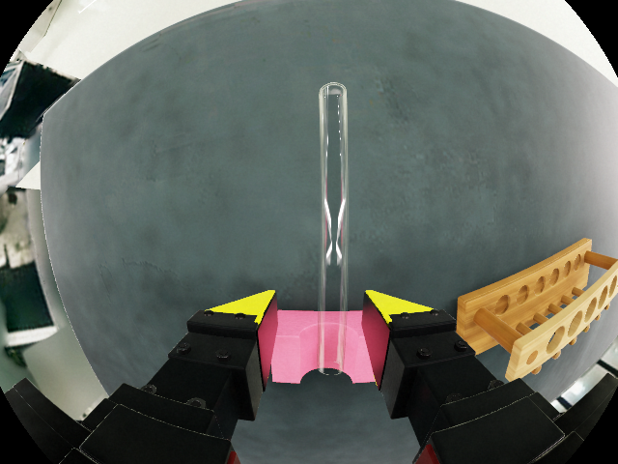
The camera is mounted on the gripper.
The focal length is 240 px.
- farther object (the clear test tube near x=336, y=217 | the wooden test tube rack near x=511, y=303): The wooden test tube rack.
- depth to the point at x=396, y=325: 64 mm.
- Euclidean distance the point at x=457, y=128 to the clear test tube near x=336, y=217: 130 mm.
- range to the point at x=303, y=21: 145 mm.
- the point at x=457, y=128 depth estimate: 154 mm.
